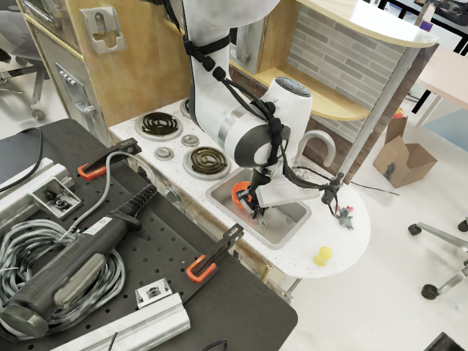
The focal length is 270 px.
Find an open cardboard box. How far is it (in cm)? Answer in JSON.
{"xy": [392, 154], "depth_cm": 174.3}
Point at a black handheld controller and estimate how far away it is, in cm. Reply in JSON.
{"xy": [20, 307], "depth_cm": 26.7}
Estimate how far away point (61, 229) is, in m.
0.373
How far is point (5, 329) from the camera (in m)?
0.313
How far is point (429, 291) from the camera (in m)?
1.297
